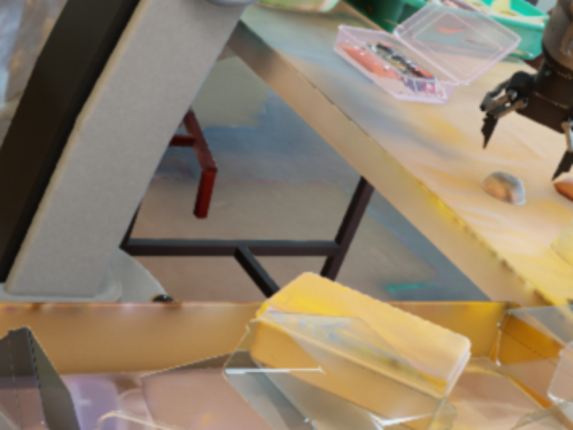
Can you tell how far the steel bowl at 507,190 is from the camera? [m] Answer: approximately 1.16 metres
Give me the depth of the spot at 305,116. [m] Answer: approximately 1.30 metres
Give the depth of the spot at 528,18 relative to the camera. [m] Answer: approximately 1.80 metres
